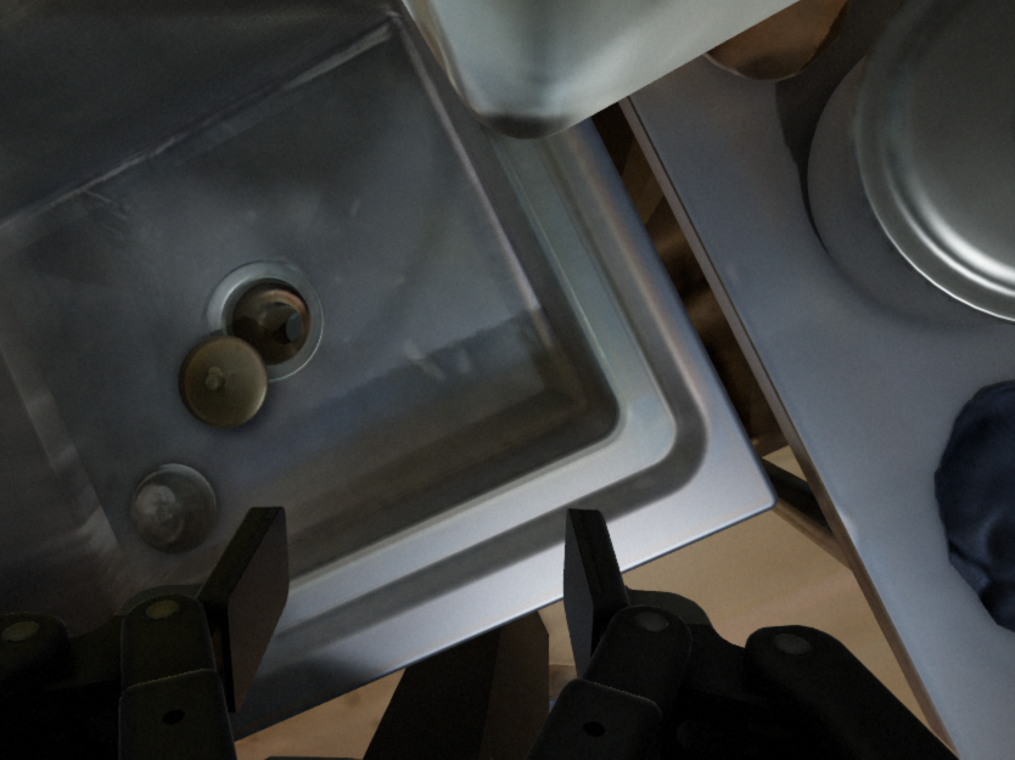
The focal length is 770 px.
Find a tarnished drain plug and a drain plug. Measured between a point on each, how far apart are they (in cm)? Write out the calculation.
Tarnished drain plug: at (230, 399), depth: about 70.0 cm
Drain plug: at (185, 522), depth: about 70.5 cm
Difference in the image plane: about 12.1 cm
Depth difference = 70.5 - 70.0 = 0.5 cm
Distance = sqrt(difference in the image plane^2 + depth difference^2) = sqrt(12.1^2 + 0.5^2) = 12.1 cm
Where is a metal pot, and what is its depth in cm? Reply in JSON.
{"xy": [842, 234], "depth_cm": 39.1}
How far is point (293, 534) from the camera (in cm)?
69.7
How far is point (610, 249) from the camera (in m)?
0.450
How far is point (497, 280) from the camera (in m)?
0.676
